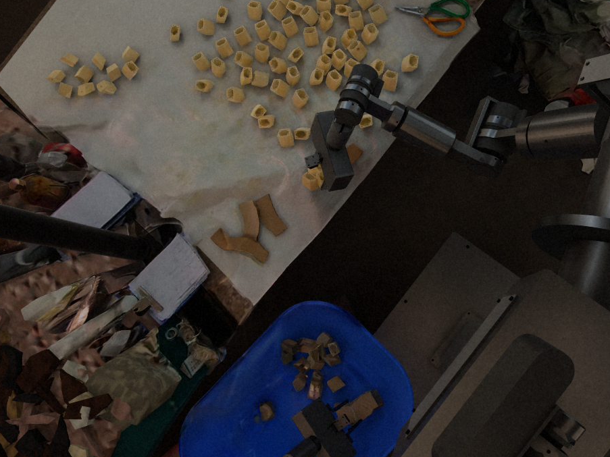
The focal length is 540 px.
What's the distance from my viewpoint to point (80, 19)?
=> Maybe 1.69m.
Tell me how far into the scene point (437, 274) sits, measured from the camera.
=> 1.60m or so.
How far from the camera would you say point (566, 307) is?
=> It's about 0.63m away.
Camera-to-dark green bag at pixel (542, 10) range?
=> I'd estimate 1.61m.
